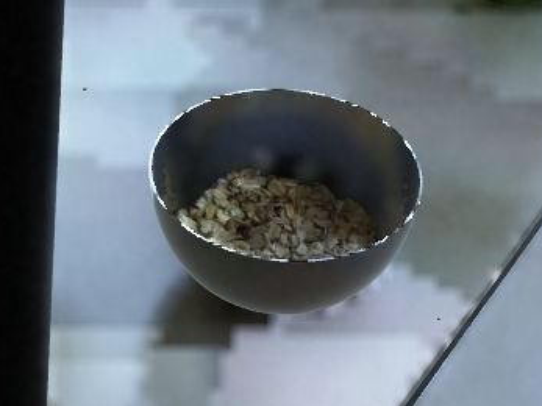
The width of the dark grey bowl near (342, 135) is 0.4 ft.
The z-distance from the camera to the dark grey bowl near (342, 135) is 5.1 ft.
